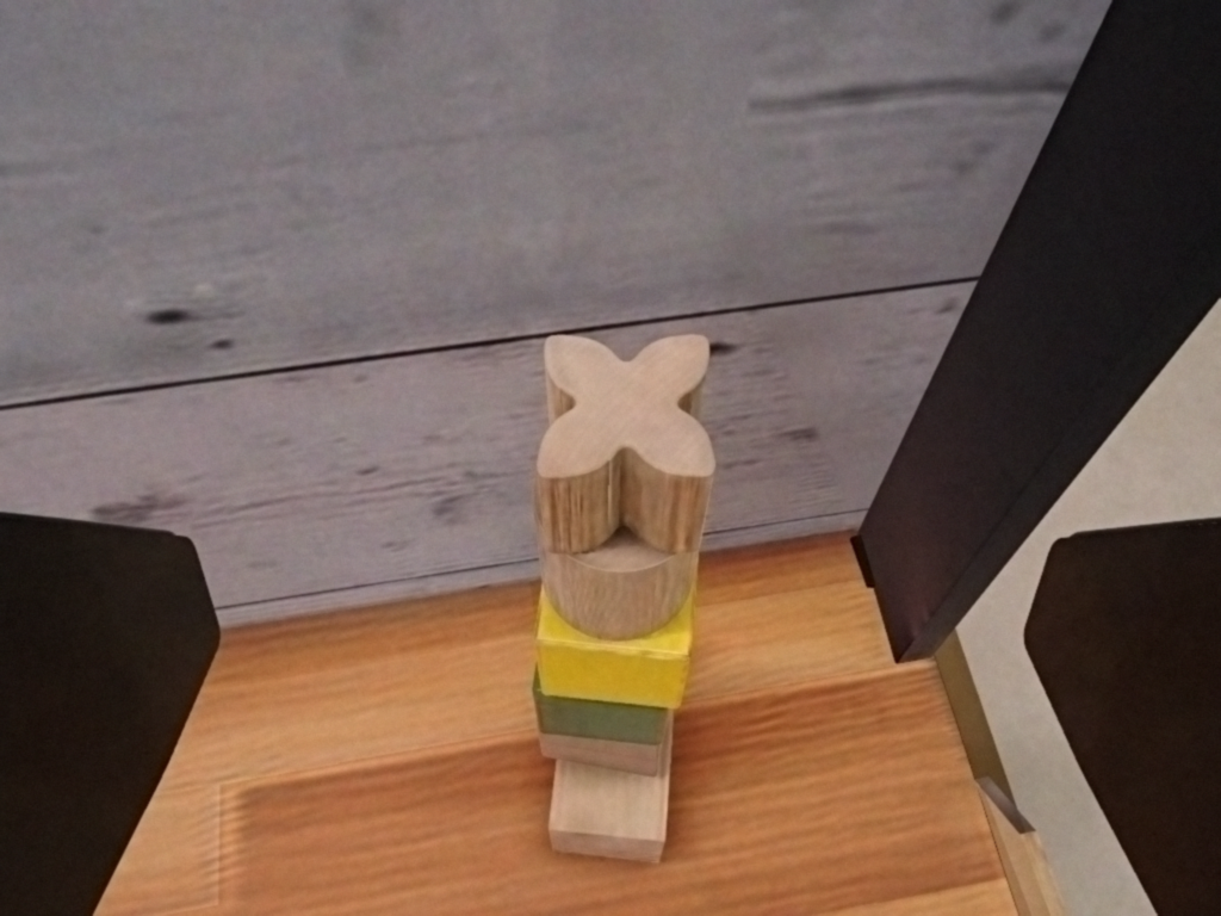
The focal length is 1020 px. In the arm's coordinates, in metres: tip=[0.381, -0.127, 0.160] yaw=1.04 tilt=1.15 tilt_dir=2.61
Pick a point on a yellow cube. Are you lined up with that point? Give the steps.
Yellow cube: at (575, 658)
Going straight down, the gripper lands at: (607, 914)
Error right in the image ≈ -0.007 m
Error up in the image ≈ 0.030 m
Image right, in the arm's axes = (cos(yaw), sin(yaw)) = (cos(1.04), sin(1.04)) = (0.506, 0.862)
Image up, in the arm's axes = (-sin(yaw), cos(yaw)) = (-0.862, 0.506)
Move = error right × image right + error up × image up = -0.007 × (0.506, 0.862) + 0.030 × (-0.862, 0.506) = (-0.029, 0.009) m
New position = tip + move = (0.381, -0.127) + (-0.029, 0.009) = (0.352, -0.118) m
Length of the move = √((-0.029)² + 0.009²) = 0.030 m
Lined up (within 0.02 m)? 0.030 ≥ 0.02, so no
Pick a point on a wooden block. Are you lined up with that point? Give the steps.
Wooden block: at (620, 817)
Going straight down, the gripper lands at: (607, 914)
Error right in the image ≈ 0.003 m
Error up in the image ≈ 0.019 m
Image right, in the arm's axes = (cos(yaw), sin(yaw)) = (cos(1.04), sin(1.04)) = (0.506, 0.862)
Image up, in the arm's axes = (-sin(yaw), cos(yaw)) = (-0.862, 0.506)
Move = error right × image right + error up × image up = 0.003 × (0.506, 0.862) + 0.019 × (-0.862, 0.506) = (-0.015, 0.012) m
New position = tip + move = (0.381, -0.127) + (-0.015, 0.012) = (0.366, -0.115) m
Length of the move = √((-0.015)² + 0.012²) = 0.019 m
Lined up (within 0.02 m)? 0.019 < 0.02, so yes
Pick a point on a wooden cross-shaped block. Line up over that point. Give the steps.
Wooden cross-shaped block: at (603, 402)
Going straight down, the gripper lands at: (607, 914)
Error right in the image ≈ -0.002 m
Error up in the image ≈ 0.045 m
Image right, in the arm's axes = (cos(yaw), sin(yaw)) = (cos(1.04), sin(1.04)) = (0.506, 0.862)
Image up, in the arm's axes = (-sin(yaw), cos(yaw)) = (-0.862, 0.506)
Move = error right × image right + error up × image up = -0.002 × (0.506, 0.862) + 0.045 × (-0.862, 0.506) = (-0.040, 0.021) m
New position = tip + move = (0.381, -0.127) + (-0.040, 0.021) = (0.341, -0.106) m
Length of the move = √((-0.040)² + 0.021²) = 0.045 m
Lined up already (within 0.02 m)? 0.045 ≥ 0.02, so no
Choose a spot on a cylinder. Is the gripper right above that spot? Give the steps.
Cylinder: at (615, 599)
Going straight down, the gripper lands at: (607, 914)
Error right in the image ≈ 0.000 m
Error up in the image ≈ 0.031 m
Image right, in the arm's axes = (cos(yaw), sin(yaw)) = (cos(1.04), sin(1.04)) = (0.506, 0.862)
Image up, in the arm's axes = (-sin(yaw), cos(yaw)) = (-0.862, 0.506)
Move = error right × image right + error up × image up = 0.000 × (0.506, 0.862) + 0.031 × (-0.862, 0.506) = (-0.027, 0.016) m
New position = tip + move = (0.381, -0.127) + (-0.027, 0.016) = (0.354, -0.111) m
Length of the move = √((-0.027)² + 0.016²) = 0.031 m
Lined up (within 0.02 m)? 0.031 ≥ 0.02, so no
